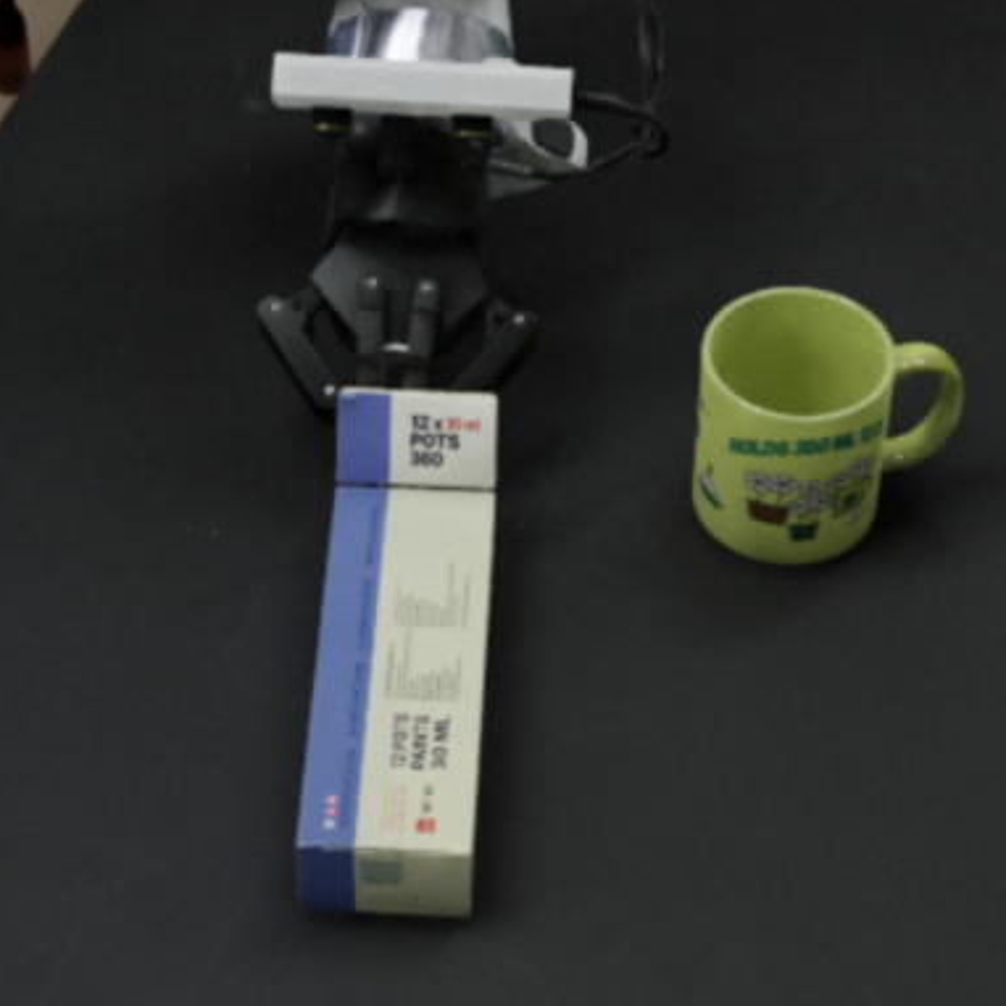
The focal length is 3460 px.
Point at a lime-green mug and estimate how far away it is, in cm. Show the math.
Location: (759, 364)
Endpoints: (735, 552), (867, 311)
Apparent span = √((867 − 735)² + (552 − 311)²) = 275 px
Physical span ≈ 12.5 cm
Distance = focal length × physical span / apparent span = 3460 × 12.5 / 275 = 157.3 cm
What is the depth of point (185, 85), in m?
1.822
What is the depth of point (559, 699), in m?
1.518
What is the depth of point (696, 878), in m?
1.447
